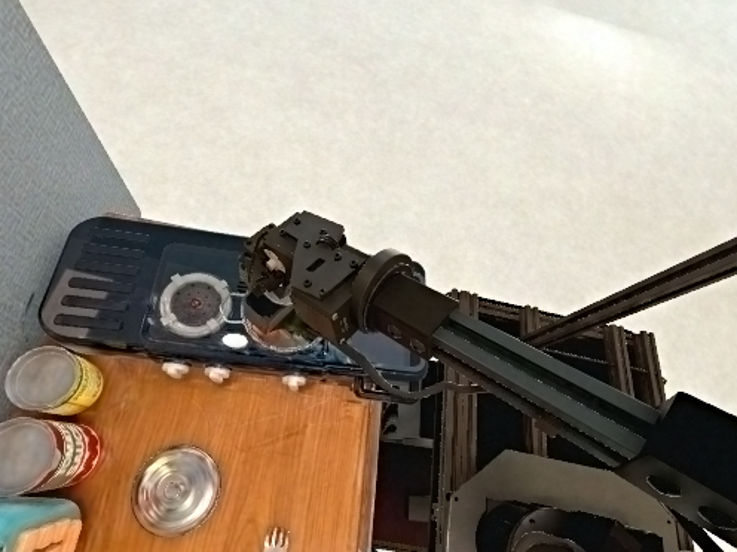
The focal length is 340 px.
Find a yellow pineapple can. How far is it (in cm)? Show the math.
Position in the image: (72, 379)
Endpoints: (50, 412), (59, 347)
Span in the image = √((59 − 50)² + (412 − 347)²) = 66 px
True span ≈ 6.7 cm
Distance = focal length × true span / span in the image = 340 × 6.7 / 66 = 34.5 cm
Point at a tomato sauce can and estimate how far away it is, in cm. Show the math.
Position in the image: (42, 450)
Endpoints: (26, 417), (41, 490)
Span in the image = √((41 − 26)² + (490 − 417)²) = 75 px
True span ≈ 6.8 cm
Distance = focal length × true span / span in the image = 340 × 6.8 / 75 = 30.8 cm
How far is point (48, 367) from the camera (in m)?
0.363
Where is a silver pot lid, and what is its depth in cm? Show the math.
Position in the image: (156, 505)
Endpoints: (147, 461), (206, 520)
Span in the image = √((206 − 147)² + (520 − 461)²) = 83 px
True span ≈ 9.3 cm
Distance = focal length × true span / span in the image = 340 × 9.3 / 83 = 38.1 cm
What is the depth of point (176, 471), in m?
0.380
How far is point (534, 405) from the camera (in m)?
0.148
